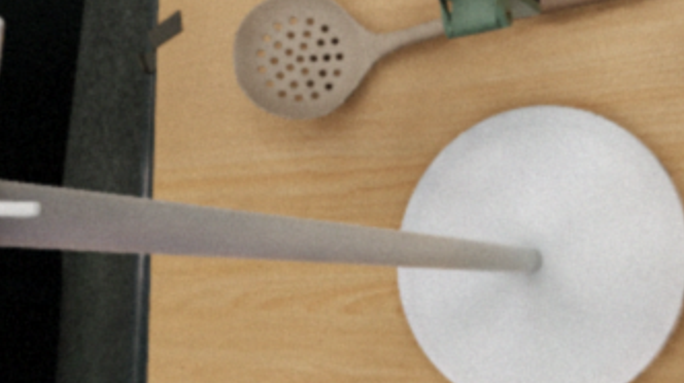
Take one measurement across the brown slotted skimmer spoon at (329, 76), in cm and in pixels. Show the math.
True span ≈ 8.6 cm
Opposite edges: (321, 117), (344, 10)
Span in the image = √((344 − 321)² + (117 − 10)²) = 109 px
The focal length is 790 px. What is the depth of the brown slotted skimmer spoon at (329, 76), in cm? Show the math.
Distance from the camera = focal length × true span ÷ span in the image = 790 × 8.6 ÷ 109 = 62.3 cm
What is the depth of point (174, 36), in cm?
73.1
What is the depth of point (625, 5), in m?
0.520
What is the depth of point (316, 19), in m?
0.628
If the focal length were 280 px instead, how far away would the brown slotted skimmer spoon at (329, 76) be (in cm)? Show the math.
Distance from the camera = focal length × true span ÷ span in the image = 280 × 8.6 ÷ 109 = 22.1 cm
